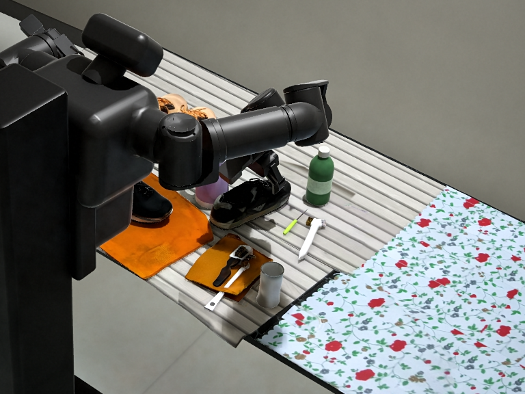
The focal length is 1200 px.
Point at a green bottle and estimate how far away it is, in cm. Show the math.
Position in the image: (323, 167)
Opposite edges: (308, 174), (332, 177)
Span in pixels = sqrt((332 - 308)^2 + (177 - 174)^2) = 24 px
Physical span ≈ 6.2 cm
Distance from the camera = focal length * physical span / span in pixels = 1200 * 6.2 / 24 = 310.0 cm
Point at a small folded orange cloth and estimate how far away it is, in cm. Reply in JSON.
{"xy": [207, 260], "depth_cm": 287.0}
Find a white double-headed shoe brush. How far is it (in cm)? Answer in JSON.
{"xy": [306, 246], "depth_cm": 293.1}
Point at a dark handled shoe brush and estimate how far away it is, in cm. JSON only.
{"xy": [223, 276], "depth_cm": 281.9}
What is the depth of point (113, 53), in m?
2.38
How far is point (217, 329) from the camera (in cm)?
272.2
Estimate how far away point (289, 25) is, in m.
4.34
